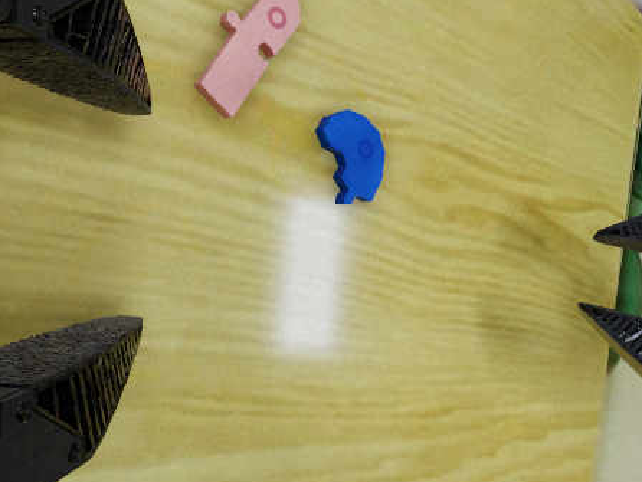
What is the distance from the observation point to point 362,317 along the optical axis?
0.316 m

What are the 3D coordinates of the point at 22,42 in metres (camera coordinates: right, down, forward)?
(-0.063, -0.042, 0.124)

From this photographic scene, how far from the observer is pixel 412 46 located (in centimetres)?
32.6

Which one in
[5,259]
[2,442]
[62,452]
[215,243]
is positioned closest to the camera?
[2,442]

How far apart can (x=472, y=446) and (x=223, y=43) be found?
11.07 inches

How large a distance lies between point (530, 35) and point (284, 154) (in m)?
0.209

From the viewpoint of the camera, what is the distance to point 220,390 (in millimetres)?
270

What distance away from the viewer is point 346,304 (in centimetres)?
30.9

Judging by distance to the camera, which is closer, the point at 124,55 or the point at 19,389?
the point at 19,389

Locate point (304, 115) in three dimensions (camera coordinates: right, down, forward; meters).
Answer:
(-0.008, -0.061, 0.287)

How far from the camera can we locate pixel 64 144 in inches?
8.84

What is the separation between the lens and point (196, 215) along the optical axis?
258 mm

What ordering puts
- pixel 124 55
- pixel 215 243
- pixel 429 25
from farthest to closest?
pixel 429 25 → pixel 215 243 → pixel 124 55

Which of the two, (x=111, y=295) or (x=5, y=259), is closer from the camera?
(x=5, y=259)

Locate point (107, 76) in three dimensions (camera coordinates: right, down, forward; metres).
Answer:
(-0.054, -0.041, 0.148)

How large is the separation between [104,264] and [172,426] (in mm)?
77

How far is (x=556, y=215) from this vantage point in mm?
413

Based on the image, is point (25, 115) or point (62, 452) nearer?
point (62, 452)

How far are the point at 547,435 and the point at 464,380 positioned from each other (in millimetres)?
104

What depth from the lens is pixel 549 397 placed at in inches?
16.55

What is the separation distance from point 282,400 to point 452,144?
0.576 feet

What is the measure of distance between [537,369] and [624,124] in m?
0.205

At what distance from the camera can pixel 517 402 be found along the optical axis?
399 millimetres
